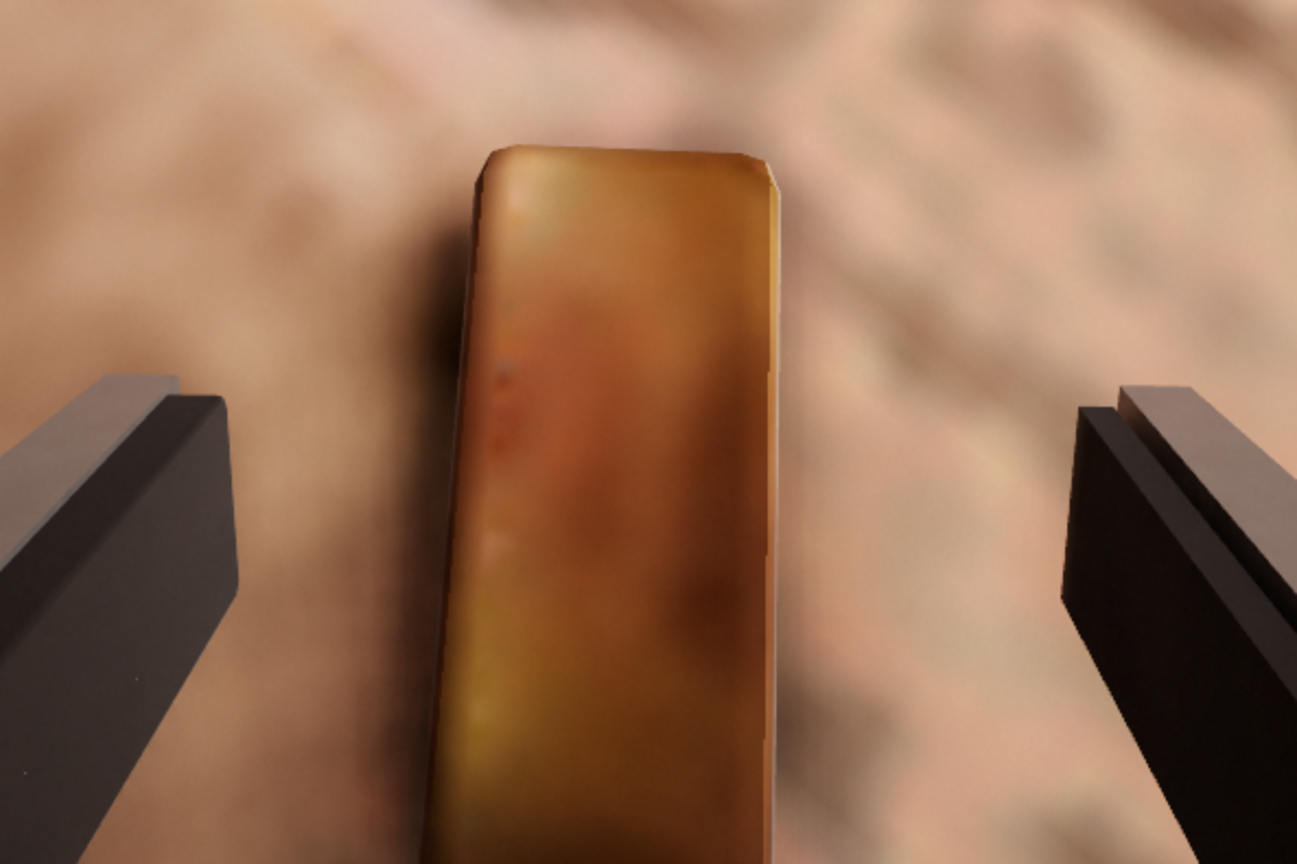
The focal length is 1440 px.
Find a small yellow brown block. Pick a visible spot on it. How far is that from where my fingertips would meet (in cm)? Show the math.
Where the fingertips would meet: at (652, 496), depth ≈ 8.3 cm
Small yellow brown block: at (604, 709), depth ≈ 8.8 cm
Forward = object depth - fingertip depth = 8.8 - 8.3 = 0.5 cm
Right of the fingertips ≈ -0.3 cm
Down from the fingertips ≈ 1.4 cm
Total distance = sqrt(forward^2 + right^2 + down^2) = sqrt(0.5^2 + (-0.3)^2 + 1.4^2) = 1.5 cm
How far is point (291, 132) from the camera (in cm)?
11.6
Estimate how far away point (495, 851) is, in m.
0.085
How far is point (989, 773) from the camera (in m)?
0.102
